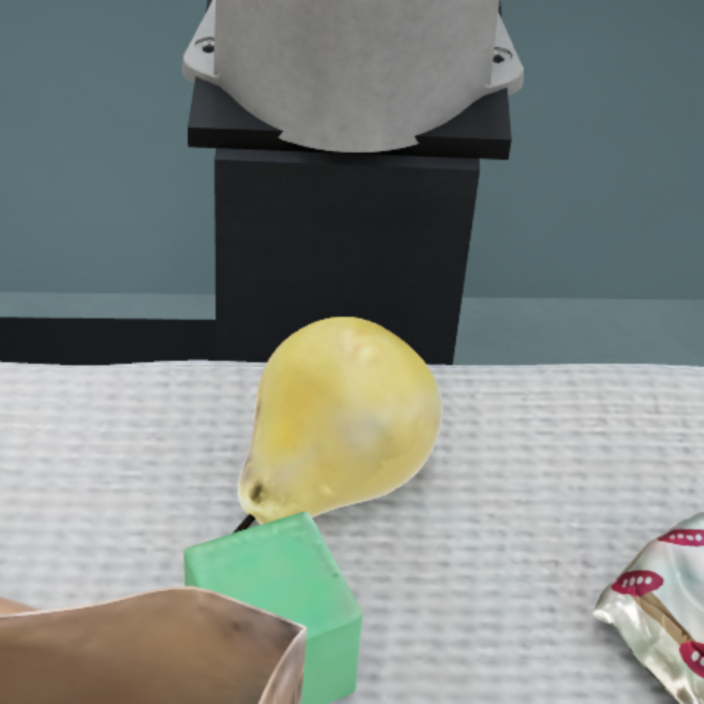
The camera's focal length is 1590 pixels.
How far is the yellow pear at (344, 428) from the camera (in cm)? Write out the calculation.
Physical size: about 7.9 cm
Edges: (327, 511), (367, 321)
Size in pixels = sqrt((367 - 327)^2 + (511 - 321)^2) = 194 px
Depth = focal length * physical size / size in pixels = 1590 * 7.9 / 194 = 64.7 cm
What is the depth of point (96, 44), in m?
2.23
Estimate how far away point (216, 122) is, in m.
0.85
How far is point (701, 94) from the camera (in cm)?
208.9
